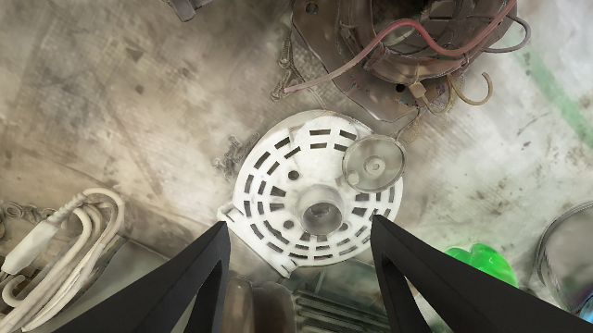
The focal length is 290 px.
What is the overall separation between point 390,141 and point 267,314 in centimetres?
14.7

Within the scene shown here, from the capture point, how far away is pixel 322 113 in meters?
0.19

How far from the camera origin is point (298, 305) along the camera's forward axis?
0.22 m

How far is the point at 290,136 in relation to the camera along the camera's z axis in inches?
7.63

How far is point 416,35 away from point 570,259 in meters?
0.21

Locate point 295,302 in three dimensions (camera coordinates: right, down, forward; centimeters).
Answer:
(-0.1, 10.4, 22.3)

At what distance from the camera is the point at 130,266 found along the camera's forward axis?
0.24m

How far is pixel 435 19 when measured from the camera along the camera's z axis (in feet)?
0.50

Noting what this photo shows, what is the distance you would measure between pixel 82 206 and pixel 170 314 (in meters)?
0.19

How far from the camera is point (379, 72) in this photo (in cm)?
12.9

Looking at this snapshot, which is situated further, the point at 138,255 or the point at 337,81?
the point at 138,255

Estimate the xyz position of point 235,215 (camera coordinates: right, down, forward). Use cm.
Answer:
(-4.6, 3.7, 22.0)

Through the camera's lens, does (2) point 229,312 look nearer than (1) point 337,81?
No

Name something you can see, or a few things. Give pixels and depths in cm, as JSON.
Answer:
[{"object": "brown stator core", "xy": [414, 60], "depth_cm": 12.6}, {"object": "translucent plastic disc", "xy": [369, 169], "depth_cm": 19.8}, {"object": "white slotted disk", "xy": [322, 185], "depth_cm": 21.1}]

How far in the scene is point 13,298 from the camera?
185 millimetres

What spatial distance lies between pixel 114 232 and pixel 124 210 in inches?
0.64

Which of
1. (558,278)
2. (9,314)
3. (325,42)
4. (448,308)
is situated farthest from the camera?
(558,278)

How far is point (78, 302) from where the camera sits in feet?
0.64
